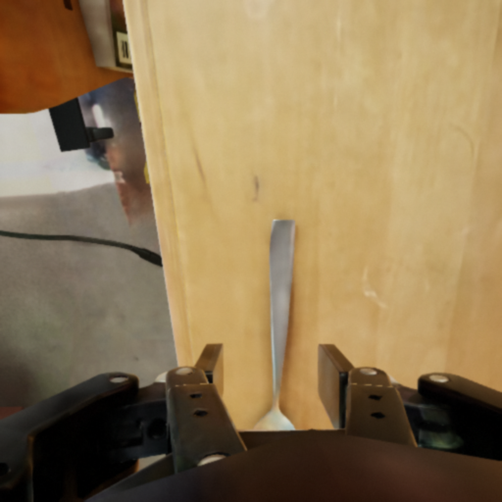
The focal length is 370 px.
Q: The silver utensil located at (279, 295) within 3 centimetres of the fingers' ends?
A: No
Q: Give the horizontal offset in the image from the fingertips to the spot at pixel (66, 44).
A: 18.3 centimetres left
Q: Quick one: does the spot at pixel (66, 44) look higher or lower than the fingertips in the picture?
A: Higher
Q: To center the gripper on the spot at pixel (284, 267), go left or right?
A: Right
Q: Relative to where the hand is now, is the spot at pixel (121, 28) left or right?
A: Left
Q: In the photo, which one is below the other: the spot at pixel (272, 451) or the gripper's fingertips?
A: The spot at pixel (272, 451)
